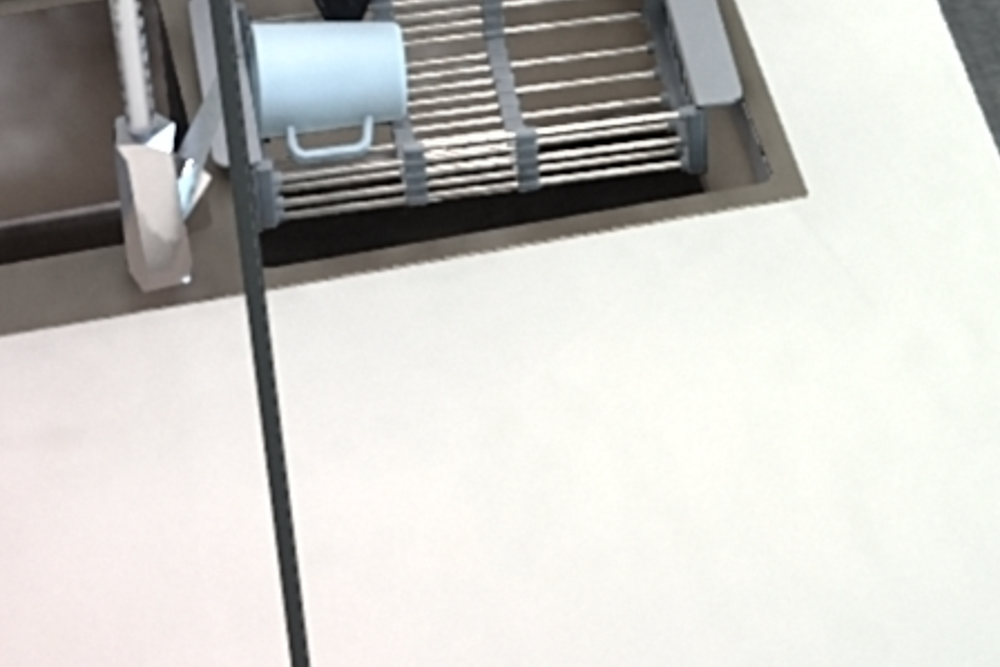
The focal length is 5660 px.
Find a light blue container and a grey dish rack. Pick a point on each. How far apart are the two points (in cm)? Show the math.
Light blue container: at (318, 92), depth ≈ 430.6 cm
Grey dish rack: at (695, 32), depth ≈ 431.0 cm
Offset in the image plane ≈ 29.1 cm
Depth offset = 431.0 - 430.6 = 0.4 cm
Total distance = sqrt(offset in the image plane^2 + depth offset^2) = sqrt(29.1^2 + 0.4^2) = 29.1 cm
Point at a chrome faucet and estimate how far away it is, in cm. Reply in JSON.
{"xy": [152, 179], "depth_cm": 406.9}
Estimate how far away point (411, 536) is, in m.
3.897
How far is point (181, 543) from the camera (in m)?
3.908
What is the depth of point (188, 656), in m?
3.817
